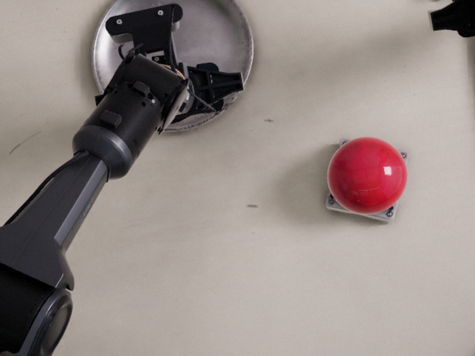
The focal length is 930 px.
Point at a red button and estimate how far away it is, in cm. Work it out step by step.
Position in the image: (383, 177)
Opposite edges: (328, 168), (406, 184)
Apparent span = √((406 - 328)² + (184 - 168)²) = 80 px
Real span ≈ 8.9 cm
Distance from the camera = focal length · real span / apparent span = 930 · 8.9 / 80 = 103.5 cm
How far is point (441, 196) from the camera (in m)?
1.088
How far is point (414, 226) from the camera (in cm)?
108.5
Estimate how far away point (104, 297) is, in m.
1.108
